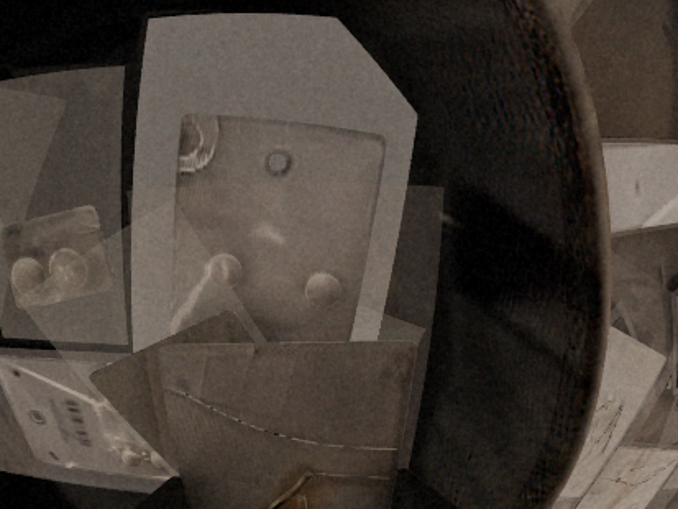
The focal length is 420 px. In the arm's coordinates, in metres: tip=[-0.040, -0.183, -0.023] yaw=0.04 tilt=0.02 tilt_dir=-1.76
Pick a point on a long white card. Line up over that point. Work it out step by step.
Long white card: at (677, 179)
Where the gripper would land: (288, 428)
Offset right in the image ≈ 0.159 m
Offset up in the image ≈ 0.087 m
Image right, in the arm's axes = (cos(yaw), sin(yaw)) = (cos(0.04), sin(0.04)) = (0.999, 0.040)
Image up, in the arm's axes = (-sin(yaw), cos(yaw)) = (-0.040, 0.999)
Move = offset right · image right + offset up · image up = 0.159 · (0.999, 0.040) + 0.087 · (-0.040, 0.999) = (0.155, 0.093) m
New position = tip + move = (-0.040, -0.183) + (0.155, 0.093) = (0.115, -0.090) m
Distance to move = √(0.155² + 0.093²) = 0.181 m
Already lined up (within 0.02 m)? 0.181 ≥ 0.02, so no
